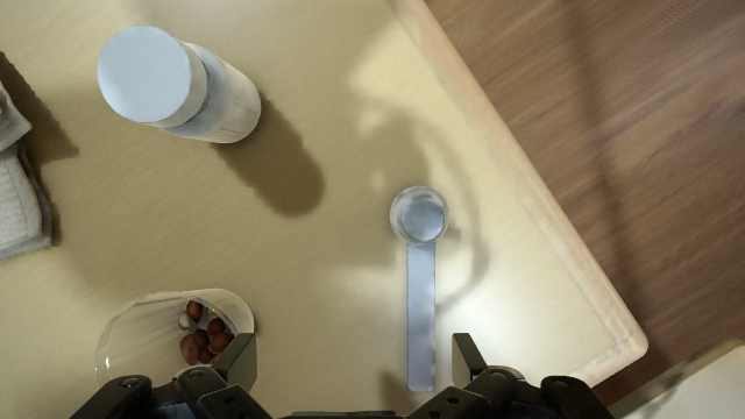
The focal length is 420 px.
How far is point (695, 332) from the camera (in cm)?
107.1
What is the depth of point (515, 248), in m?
0.290
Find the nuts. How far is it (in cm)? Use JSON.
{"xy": [192, 347], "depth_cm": 29.1}
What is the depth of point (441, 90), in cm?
28.1
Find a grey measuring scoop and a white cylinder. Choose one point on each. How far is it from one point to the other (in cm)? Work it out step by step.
Grey measuring scoop: pixel (426, 211), depth ≈ 25.8 cm
White cylinder: pixel (160, 80), depth ≈ 19.0 cm
Gap in the image plane ≈ 14.3 cm
Depth gap = 25.8 − 19.0 = 6.8 cm
Distance = √(gap in the image plane² + depth gap²) = √(14.3² + 6.8²) = 15.8 cm
